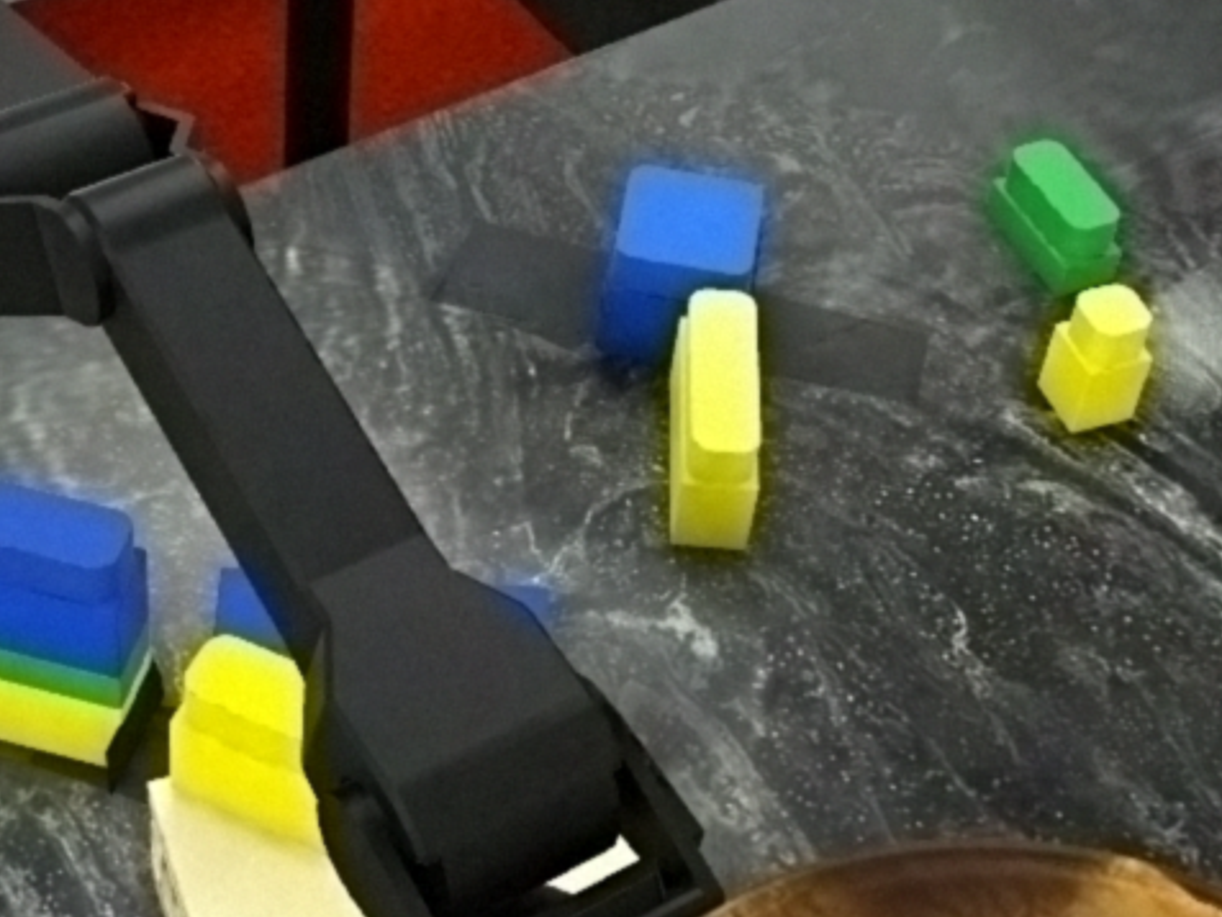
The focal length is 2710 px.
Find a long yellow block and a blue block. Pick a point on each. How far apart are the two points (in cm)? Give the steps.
Long yellow block: at (720, 494), depth ≈ 110.0 cm
Blue block: at (676, 227), depth ≈ 117.3 cm
Offset across the image ≈ 11.2 cm
Depth offset = 117.3 − 110.0 = 7.3 cm
Distance = √(offset across the image² + depth offset²) = √(11.2² + 7.3²) = 13.4 cm
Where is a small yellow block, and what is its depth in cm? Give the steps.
Location: (1087, 386)
Edges: (1074, 431), (1123, 285)
Apparent size = √((1123 − 1074)² + (431 − 285)²) = 154 px
Physical size ≈ 6.7 cm
Depth = focal length × physical size / apparent size = 2710 × 6.7 / 154 = 117.9 cm
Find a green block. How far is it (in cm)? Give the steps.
Location: (1043, 201)
Edges: (1011, 161), (1109, 279)
Apparent size = √((1109 − 1011)² + (279 − 161)²) = 153 px
Physical size ≈ 7.1 cm
Depth = focal length × physical size / apparent size = 2710 × 7.1 / 153 = 125.8 cm
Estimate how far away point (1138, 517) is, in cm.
115.6
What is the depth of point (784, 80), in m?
1.339
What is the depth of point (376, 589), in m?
0.703
